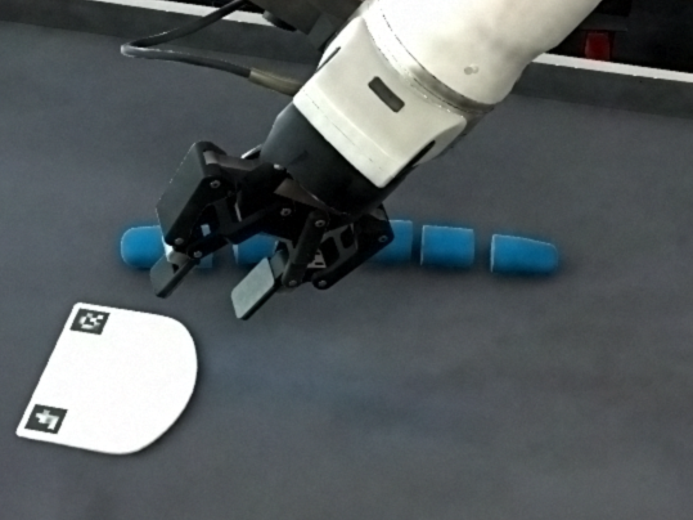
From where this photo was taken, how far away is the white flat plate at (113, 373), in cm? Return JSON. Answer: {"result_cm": 104.8}
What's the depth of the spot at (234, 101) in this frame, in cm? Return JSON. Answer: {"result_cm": 126.8}
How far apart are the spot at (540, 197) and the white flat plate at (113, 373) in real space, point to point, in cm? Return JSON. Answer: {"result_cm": 33.9}
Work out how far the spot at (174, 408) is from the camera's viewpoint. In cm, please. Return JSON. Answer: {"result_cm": 102.8}
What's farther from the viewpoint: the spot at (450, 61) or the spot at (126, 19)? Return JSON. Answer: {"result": "spot at (126, 19)"}
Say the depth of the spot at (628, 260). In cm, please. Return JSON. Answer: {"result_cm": 115.9}
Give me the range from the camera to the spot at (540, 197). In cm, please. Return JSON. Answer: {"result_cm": 120.3}
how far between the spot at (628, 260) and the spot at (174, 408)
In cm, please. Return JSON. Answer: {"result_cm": 33.3}
